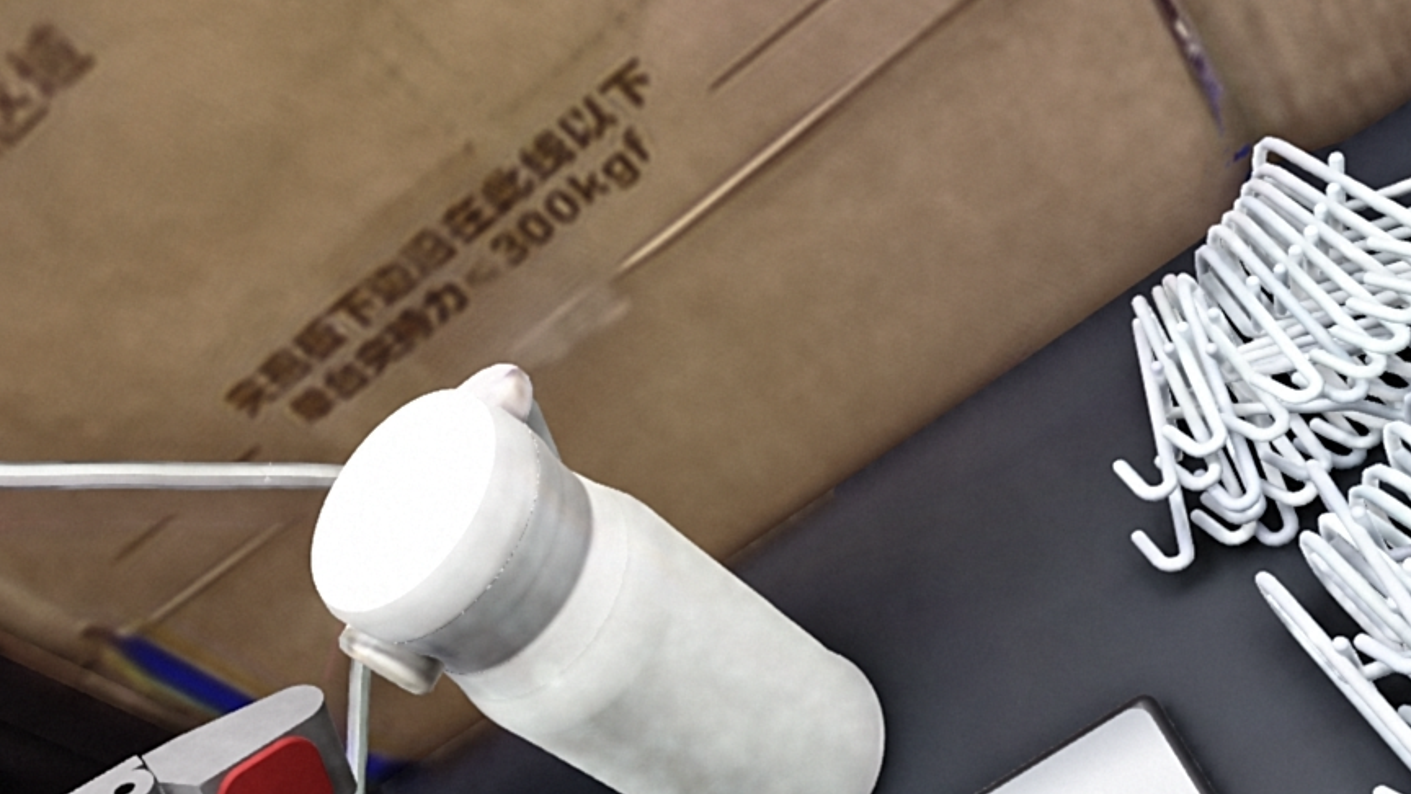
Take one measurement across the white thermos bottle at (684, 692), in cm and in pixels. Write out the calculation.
True size ~ 6.3 cm
Edge pixels: (619, 790), (753, 591)
Size in the image = sqrt((753 - 619)**2 + (790 - 591)**2) = 240 px
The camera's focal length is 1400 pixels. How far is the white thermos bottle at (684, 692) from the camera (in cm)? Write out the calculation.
Depth = focal length * true size / size in the image = 1400 * 6.3 / 240 = 36.8 cm
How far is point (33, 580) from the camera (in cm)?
43.0
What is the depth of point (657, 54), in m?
0.349
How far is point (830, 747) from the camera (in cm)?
38.6
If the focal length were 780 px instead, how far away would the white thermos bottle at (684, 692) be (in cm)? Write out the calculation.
Depth = focal length * true size / size in the image = 780 * 6.3 / 240 = 20.5 cm
